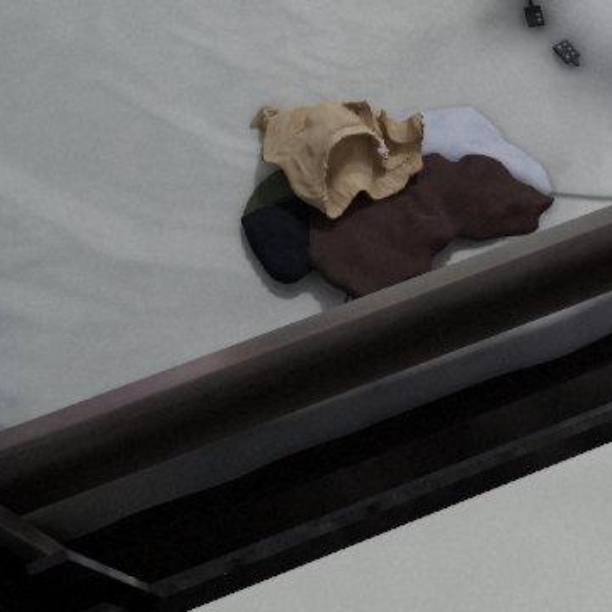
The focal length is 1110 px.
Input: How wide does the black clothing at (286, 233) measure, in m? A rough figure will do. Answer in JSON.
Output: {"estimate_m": 0.1}
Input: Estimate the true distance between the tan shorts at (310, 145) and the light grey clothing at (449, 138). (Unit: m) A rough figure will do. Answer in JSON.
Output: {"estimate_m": 0.3}
